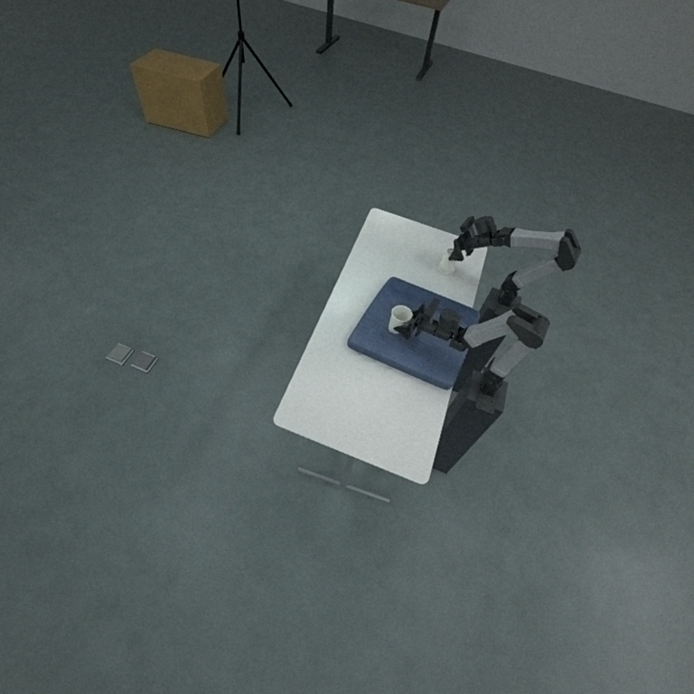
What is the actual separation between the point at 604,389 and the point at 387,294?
1700 mm

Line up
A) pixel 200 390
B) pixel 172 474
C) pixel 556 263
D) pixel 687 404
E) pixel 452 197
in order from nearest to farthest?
pixel 556 263, pixel 172 474, pixel 200 390, pixel 687 404, pixel 452 197

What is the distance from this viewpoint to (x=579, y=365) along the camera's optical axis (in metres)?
2.58

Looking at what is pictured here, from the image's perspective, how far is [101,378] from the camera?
86.40 inches

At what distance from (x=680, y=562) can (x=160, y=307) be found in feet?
10.16

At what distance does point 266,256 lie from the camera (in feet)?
9.42

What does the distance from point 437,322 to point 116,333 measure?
6.263 ft

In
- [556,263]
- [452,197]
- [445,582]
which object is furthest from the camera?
[452,197]

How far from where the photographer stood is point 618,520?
80.00 inches

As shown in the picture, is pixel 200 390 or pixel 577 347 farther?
pixel 577 347

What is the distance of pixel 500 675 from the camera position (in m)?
1.62

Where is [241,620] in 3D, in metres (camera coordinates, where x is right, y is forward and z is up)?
(-0.426, 1.638, -1.107)

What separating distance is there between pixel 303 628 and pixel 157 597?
60.7 cm

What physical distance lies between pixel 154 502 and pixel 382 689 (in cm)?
122.3

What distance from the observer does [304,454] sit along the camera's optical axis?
2.06 m

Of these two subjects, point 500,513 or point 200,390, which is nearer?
point 500,513

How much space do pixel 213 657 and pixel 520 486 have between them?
61.89 inches

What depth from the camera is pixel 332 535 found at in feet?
6.09

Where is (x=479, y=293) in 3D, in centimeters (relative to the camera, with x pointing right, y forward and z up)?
(94.0, 287.2, 38.2)

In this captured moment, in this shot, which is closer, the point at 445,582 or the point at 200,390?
the point at 445,582

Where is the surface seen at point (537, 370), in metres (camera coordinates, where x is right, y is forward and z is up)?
(1.186, 2.524, -0.149)

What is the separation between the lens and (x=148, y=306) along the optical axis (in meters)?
2.51

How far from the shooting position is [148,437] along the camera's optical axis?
6.665 ft
